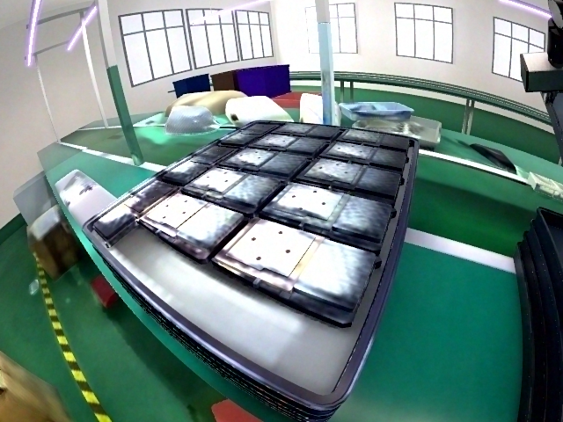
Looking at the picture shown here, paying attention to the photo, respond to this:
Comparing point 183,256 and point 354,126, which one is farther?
point 354,126

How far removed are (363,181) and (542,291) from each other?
33.4 centimetres

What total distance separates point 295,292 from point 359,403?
0.189 meters

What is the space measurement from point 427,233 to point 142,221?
47.6cm

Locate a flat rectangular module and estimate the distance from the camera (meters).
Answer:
(284, 266), 0.174 meters

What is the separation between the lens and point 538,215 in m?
0.252

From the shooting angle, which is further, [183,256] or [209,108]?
[209,108]

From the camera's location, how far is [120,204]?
0.290m

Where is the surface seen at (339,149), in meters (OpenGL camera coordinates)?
(0.083, 0.089, -0.339)

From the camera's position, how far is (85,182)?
772 millimetres

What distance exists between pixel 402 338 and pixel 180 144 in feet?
3.601

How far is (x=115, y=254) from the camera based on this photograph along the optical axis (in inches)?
8.56

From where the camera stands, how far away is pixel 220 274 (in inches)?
7.46

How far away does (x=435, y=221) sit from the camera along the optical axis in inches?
17.96

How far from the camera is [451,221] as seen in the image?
0.447 m

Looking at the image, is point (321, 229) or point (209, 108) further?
point (209, 108)

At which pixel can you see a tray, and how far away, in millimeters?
(293, 342), 138 millimeters

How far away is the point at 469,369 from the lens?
0.670 feet

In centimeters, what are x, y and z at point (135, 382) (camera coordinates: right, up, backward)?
(-69.6, -82.2, -82.7)
